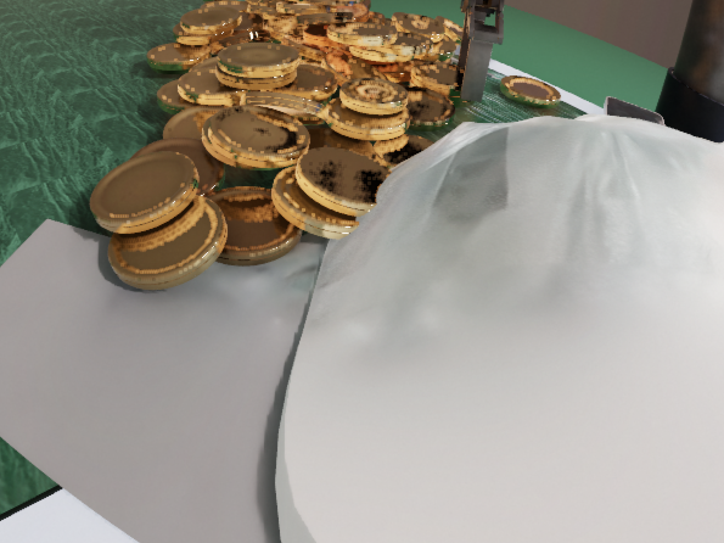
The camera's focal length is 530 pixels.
Distance, the point at x=357, y=459 to the point at x=647, y=158?
[A] 0.803 m
[B] 0.439 m
[C] 0.240 m
[D] 0.131 m
[C]
Distance, the point at x=130, y=202 to the point at x=703, y=515?
[A] 1.106 m
[B] 0.332 m
[C] 0.606 m
[B]
Distance, the point at x=667, y=262 to the point at x=368, y=488?
[A] 0.263 m
[B] 0.172 m
[B]
Distance from camera: which is greater, the point at x=130, y=202 or the point at x=703, y=515?
[A] the point at x=130, y=202
[B] the point at x=703, y=515
[A]
